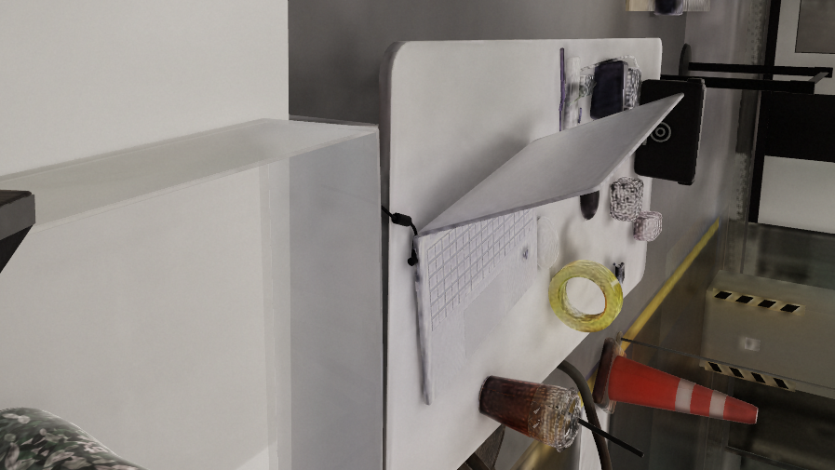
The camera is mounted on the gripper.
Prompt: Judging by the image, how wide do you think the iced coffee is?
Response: Approximately 7.4 cm.

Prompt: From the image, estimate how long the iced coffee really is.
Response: Approximately 13.9 cm.

